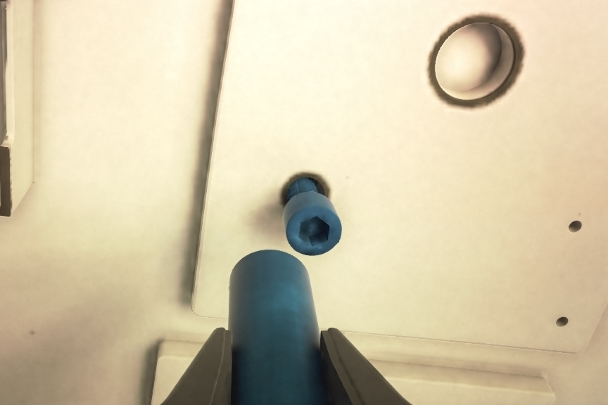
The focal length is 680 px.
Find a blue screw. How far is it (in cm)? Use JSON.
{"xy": [302, 219], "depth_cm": 14.8}
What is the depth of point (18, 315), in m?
0.191
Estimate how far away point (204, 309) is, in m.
0.181
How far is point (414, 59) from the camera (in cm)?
15.2
